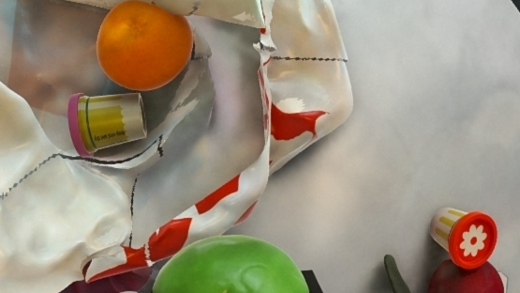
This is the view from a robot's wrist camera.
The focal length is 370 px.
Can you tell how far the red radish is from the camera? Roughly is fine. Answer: 29 cm
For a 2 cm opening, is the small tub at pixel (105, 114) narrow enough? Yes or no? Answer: no
